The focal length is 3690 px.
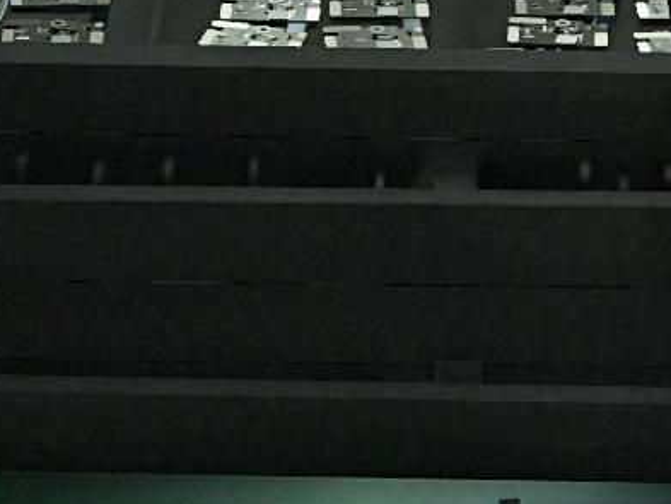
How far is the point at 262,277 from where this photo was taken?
4.299 ft

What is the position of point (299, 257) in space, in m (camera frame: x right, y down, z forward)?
(-0.013, 0.002, 1.306)

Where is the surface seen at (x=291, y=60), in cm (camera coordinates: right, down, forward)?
(-1.6, -6.8, 130.3)

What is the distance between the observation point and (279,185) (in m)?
1.32

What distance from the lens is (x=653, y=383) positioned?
132.7 centimetres

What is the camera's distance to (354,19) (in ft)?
4.49

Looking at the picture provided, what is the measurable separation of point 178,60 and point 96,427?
5.23 inches

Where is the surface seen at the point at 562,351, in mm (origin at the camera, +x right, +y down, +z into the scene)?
(81, 36, 1320)

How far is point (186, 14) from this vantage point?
4.502 feet

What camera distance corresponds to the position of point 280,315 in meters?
1.32

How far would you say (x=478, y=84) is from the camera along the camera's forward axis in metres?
1.30

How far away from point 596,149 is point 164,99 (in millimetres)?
154

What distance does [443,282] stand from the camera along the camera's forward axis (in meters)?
1.31

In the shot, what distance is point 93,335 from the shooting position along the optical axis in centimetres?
132.3
